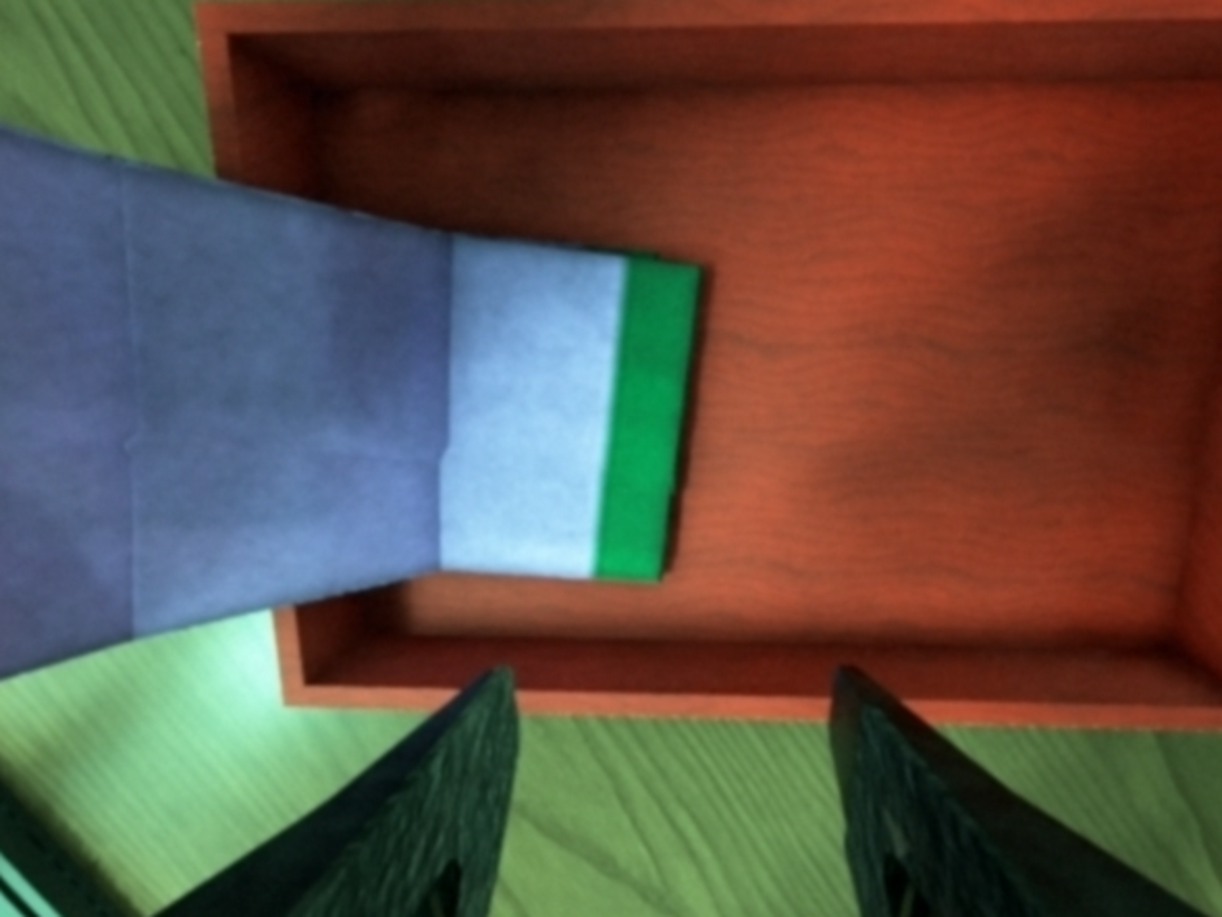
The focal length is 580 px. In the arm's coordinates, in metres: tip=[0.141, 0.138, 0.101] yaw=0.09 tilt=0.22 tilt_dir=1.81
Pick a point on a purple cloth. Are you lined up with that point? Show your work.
Purple cloth: pixel (42, 394)
Where the gripper would land: (681, 501)
Gap right in the picture ≈ -0.141 m
Gap up in the picture ≈ 0.045 m
Picture right, in the arm's axes = (cos(yaw), sin(yaw)) = (cos(0.09), sin(0.09)) = (0.996, 0.090)
Picture up, in the arm's axes = (-sin(yaw), cos(yaw)) = (-0.090, 0.996)
Move = gap right * picture right + gap up * picture up = -0.141 * (0.996, 0.090) + 0.045 * (-0.090, 0.996) = (-0.144, 0.032) m
Goal = tip + move = (0.141, 0.138) + (-0.144, 0.032) = (-0.003, 0.170) m
Length of the move = sqrt((-0.144)^2 + 0.032^2) = 0.148 m
Lined up (within 0.02 m)? 0.148 >= 0.02, so no
